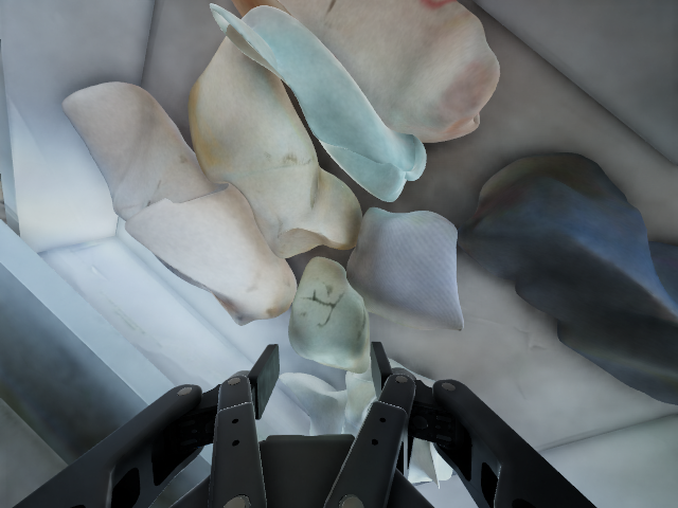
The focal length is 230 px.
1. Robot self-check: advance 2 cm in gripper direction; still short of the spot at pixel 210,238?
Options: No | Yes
No
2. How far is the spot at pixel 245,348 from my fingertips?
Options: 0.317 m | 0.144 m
0.144 m
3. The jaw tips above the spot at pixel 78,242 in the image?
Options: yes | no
no
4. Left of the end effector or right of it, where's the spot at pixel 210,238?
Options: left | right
left
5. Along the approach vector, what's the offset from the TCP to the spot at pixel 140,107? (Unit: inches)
0.8 in.
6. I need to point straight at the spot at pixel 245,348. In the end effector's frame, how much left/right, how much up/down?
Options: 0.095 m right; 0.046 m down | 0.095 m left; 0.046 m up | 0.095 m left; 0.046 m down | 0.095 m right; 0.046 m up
0.095 m left; 0.046 m down
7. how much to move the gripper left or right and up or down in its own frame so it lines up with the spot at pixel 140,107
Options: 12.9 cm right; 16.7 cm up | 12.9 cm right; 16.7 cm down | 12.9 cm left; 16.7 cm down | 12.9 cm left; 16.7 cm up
12.9 cm left; 16.7 cm up
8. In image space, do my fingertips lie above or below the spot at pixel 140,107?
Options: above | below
below
